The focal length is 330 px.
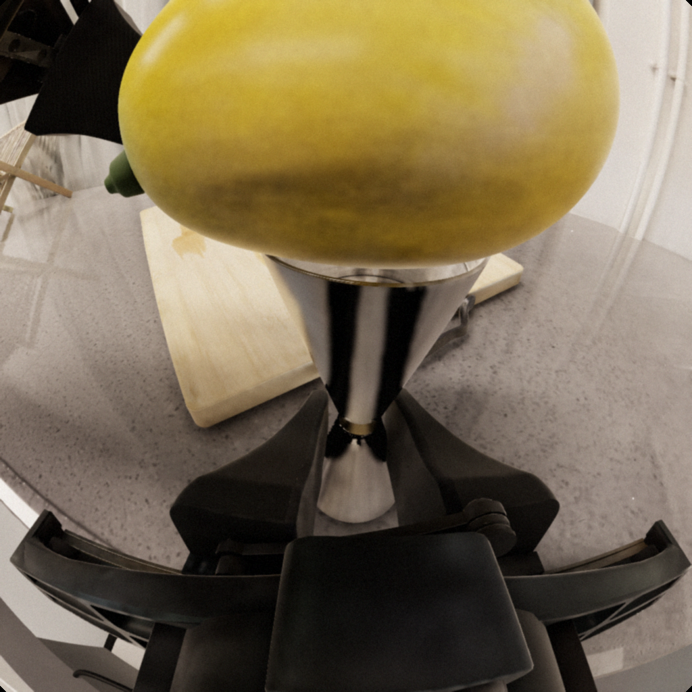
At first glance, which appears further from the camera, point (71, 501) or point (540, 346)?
point (540, 346)

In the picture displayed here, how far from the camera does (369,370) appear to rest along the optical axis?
67 millimetres

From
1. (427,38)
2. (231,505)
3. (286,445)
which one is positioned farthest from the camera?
(286,445)

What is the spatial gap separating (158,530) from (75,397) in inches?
4.49

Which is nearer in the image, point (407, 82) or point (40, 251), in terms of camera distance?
point (407, 82)

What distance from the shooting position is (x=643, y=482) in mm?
126

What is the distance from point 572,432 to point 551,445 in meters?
0.020

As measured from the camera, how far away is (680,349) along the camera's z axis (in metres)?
0.212

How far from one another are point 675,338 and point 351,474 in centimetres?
36.1

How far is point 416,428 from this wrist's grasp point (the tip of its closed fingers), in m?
0.041

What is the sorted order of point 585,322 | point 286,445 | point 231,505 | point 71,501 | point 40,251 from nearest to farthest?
point 231,505, point 286,445, point 71,501, point 585,322, point 40,251

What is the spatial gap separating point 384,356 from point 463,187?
40mm

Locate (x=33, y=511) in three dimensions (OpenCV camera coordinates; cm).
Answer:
(-16.5, 8.7, 10.5)

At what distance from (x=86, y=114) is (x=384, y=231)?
10.7 centimetres

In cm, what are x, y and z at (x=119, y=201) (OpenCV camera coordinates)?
(-42.1, -26.9, 48.3)

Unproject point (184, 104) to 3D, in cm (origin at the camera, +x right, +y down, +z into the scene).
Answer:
(-1.5, -2.3, 2.3)

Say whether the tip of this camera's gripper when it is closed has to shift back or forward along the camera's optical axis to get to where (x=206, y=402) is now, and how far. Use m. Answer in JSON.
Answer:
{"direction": "forward", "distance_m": 0.023}

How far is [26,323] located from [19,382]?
0.096m

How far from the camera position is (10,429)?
137 millimetres

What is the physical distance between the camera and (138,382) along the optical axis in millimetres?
176

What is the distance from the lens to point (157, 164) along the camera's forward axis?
0.029m

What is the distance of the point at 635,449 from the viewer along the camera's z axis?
14.3 centimetres

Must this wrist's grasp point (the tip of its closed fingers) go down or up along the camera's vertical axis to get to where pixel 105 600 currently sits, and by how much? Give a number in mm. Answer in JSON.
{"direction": "down", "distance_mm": 18}

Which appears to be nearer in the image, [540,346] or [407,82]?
[407,82]

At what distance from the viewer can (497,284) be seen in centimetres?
23.9

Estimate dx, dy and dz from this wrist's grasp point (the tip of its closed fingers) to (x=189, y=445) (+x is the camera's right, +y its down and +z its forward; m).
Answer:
(-0.082, 0.026, 0.026)

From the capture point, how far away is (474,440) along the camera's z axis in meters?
0.155
